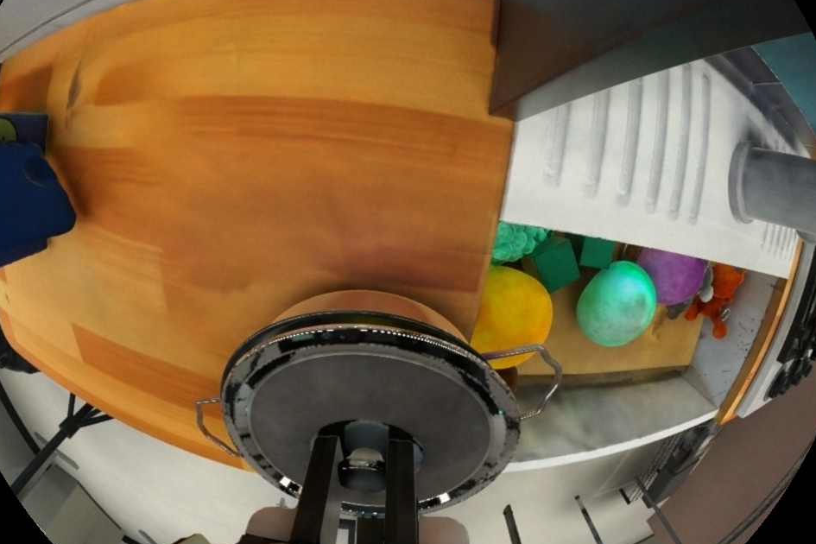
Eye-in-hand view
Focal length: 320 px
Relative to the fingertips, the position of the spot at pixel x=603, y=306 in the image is higher.
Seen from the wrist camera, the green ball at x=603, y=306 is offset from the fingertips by 149 millimetres right.
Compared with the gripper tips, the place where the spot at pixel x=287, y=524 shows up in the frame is lower.
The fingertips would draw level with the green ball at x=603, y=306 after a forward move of 101 millimetres.
